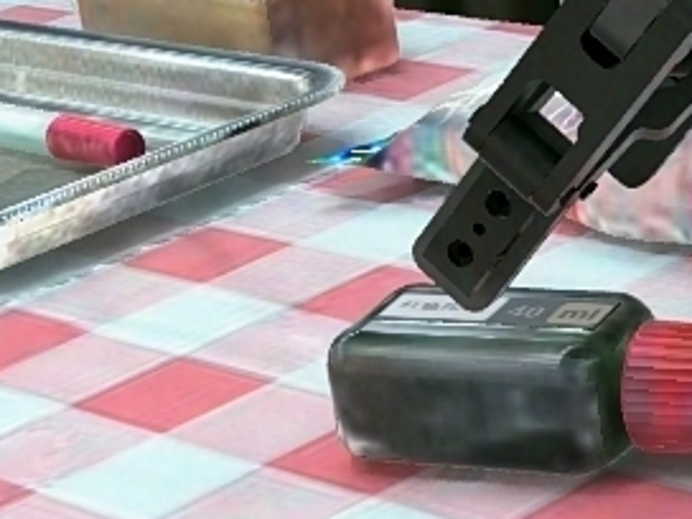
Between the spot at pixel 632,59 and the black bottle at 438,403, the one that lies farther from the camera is the black bottle at 438,403.
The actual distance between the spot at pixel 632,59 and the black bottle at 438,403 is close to 6 inches.
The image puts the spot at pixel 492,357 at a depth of 27 inches.
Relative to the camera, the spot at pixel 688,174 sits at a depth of 32 inches.
